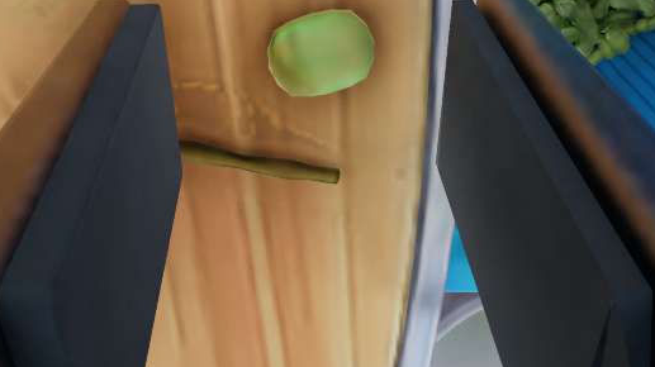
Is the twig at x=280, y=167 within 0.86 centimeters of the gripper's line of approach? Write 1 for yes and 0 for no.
0

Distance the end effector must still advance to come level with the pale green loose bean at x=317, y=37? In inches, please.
That'd be 0.5 inches.

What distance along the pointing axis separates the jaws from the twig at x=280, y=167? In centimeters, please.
1.4 centimeters ahead.

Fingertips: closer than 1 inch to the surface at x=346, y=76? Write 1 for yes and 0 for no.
1

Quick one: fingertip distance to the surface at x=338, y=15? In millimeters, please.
roughly 15 millimeters

